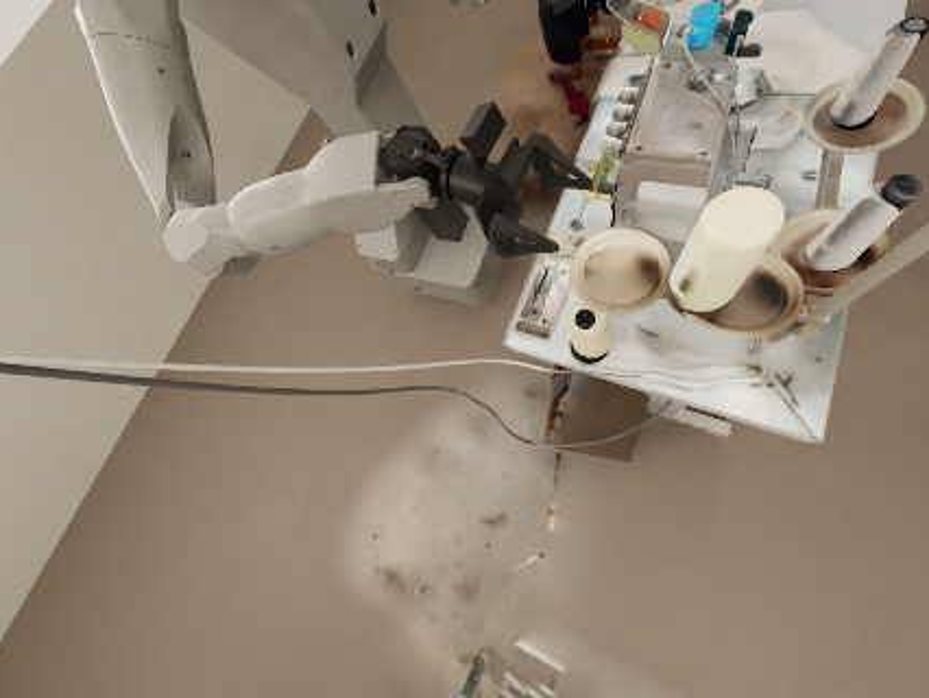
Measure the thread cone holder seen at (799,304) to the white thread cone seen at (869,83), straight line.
About 29.7 centimeters, straight-line.
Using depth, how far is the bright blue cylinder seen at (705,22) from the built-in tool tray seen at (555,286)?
It comes to 42.9 centimeters.
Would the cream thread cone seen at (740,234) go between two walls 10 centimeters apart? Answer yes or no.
Yes
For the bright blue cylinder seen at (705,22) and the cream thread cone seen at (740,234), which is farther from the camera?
The bright blue cylinder sits farther back.
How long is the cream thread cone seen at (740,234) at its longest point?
Estimated 15.2 centimeters.
